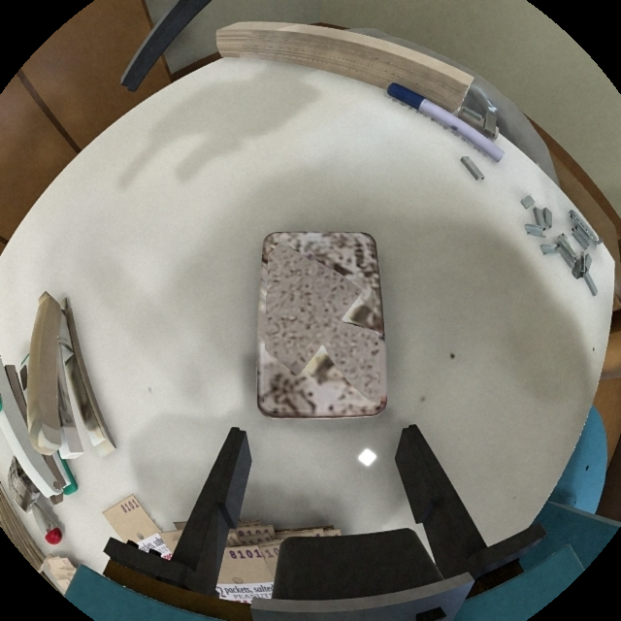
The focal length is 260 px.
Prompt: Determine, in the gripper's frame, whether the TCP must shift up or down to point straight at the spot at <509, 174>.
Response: Up

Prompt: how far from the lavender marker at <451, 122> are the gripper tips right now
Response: 286 millimeters

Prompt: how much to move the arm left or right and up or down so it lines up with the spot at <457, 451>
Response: 80 millimeters right, 21 millimeters down

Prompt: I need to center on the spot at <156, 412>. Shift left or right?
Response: Left

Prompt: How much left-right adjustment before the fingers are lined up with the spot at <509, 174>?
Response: 190 millimeters right

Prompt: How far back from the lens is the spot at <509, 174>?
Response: 179 millimeters

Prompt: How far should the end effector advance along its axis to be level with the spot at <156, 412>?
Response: 17 millimeters

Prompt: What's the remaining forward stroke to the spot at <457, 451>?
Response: 5 millimeters

